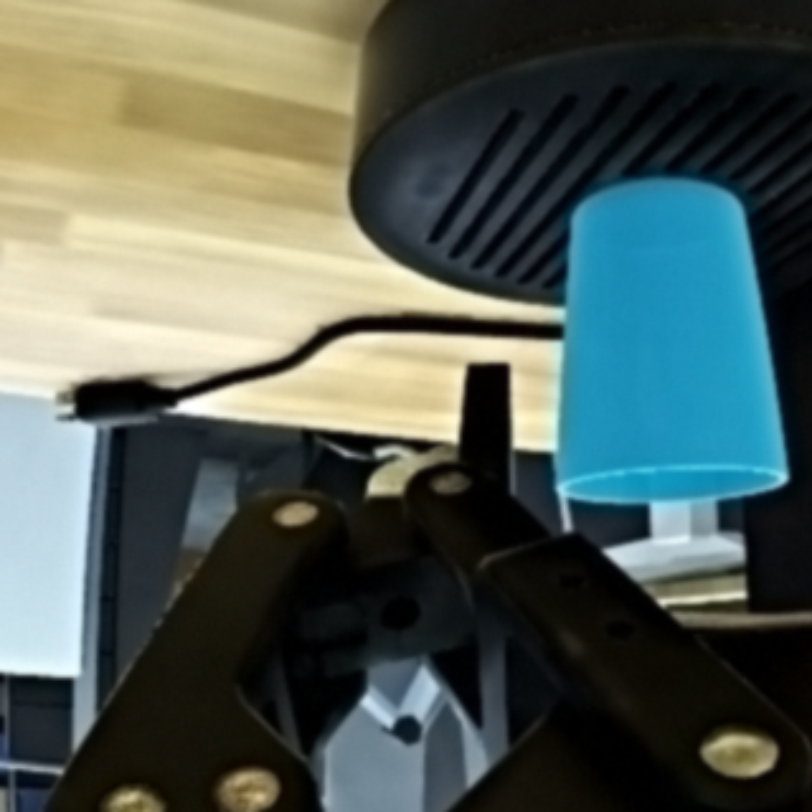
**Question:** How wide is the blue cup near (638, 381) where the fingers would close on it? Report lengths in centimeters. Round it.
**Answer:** Somewhere near 4 centimetres.

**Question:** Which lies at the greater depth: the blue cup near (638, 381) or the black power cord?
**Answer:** The black power cord is deeper.

